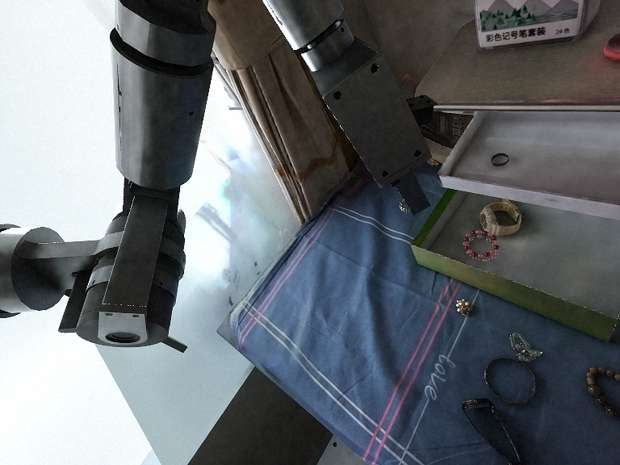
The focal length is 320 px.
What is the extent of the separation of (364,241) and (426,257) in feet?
0.53

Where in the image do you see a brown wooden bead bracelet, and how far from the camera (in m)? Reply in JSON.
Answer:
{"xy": [591, 388], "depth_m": 0.389}

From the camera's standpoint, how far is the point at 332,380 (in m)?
0.55

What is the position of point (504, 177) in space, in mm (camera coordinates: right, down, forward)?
(238, -68, 393)

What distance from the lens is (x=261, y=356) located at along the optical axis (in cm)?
63.3

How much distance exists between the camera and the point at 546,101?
38.6 centimetres

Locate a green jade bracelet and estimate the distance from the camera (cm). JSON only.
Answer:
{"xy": [531, 351], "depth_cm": 44.0}

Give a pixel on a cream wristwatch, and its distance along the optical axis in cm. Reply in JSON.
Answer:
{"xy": [494, 227], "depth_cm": 54.8}

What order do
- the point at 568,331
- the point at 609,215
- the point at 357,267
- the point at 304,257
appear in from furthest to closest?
the point at 304,257
the point at 357,267
the point at 568,331
the point at 609,215

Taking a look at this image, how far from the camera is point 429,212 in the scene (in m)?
0.67

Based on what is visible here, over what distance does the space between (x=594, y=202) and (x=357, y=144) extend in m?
0.25

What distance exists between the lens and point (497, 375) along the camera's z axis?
1.469 feet

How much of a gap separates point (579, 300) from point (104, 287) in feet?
1.95

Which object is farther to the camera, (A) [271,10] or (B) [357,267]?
(B) [357,267]

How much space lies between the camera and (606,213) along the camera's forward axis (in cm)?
31.0

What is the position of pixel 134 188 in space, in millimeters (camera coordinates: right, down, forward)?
(-181, -45, 331)

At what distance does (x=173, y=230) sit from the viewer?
35.3 cm

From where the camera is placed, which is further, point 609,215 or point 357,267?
point 357,267

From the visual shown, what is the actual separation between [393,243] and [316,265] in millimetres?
174

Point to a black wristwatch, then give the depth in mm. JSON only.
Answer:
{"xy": [475, 404], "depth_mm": 412}

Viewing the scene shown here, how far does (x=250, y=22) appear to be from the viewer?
498 millimetres
